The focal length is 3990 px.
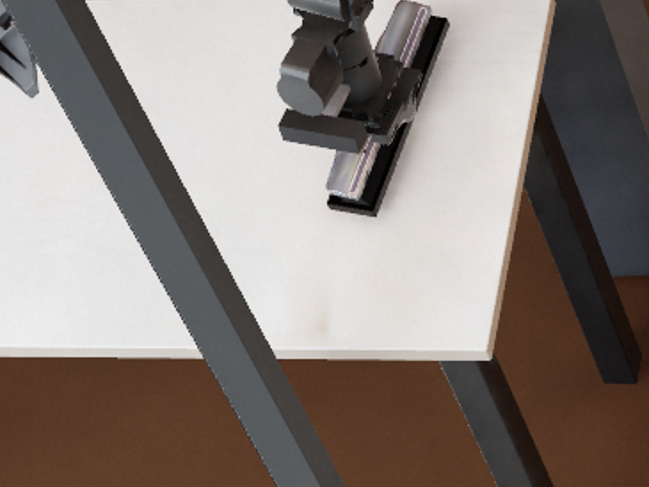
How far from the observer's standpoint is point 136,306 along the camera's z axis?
4.373 meters

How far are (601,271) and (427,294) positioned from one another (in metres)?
0.615

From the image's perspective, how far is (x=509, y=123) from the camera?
14.347 ft

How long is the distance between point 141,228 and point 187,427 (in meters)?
1.408

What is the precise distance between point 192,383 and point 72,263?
32.18 inches

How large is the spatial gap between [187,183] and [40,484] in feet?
2.868

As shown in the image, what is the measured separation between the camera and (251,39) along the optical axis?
452.4cm

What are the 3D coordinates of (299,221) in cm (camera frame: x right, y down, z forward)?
(-2.7, -2.4, 437.7)

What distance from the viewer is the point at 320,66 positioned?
164.45 inches

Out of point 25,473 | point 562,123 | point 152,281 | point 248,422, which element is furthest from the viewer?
point 25,473

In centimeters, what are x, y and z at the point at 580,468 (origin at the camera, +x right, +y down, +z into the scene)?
(32.1, 28.2, 500.4)

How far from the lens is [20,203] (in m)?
4.487

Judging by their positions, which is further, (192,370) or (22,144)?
(192,370)

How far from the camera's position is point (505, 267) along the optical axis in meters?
4.296

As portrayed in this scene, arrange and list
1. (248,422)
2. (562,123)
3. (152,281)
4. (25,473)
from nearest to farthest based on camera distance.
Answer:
(248,422)
(152,281)
(562,123)
(25,473)

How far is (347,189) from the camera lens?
14.182ft

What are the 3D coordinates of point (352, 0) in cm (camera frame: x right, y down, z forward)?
(3.0, -25.3, 415.1)

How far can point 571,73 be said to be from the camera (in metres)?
4.739

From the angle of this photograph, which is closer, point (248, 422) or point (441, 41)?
point (248, 422)

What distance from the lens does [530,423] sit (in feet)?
16.589

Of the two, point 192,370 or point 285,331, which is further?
point 192,370

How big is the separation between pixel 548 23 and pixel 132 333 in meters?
0.579

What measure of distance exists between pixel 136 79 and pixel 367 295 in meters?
0.427
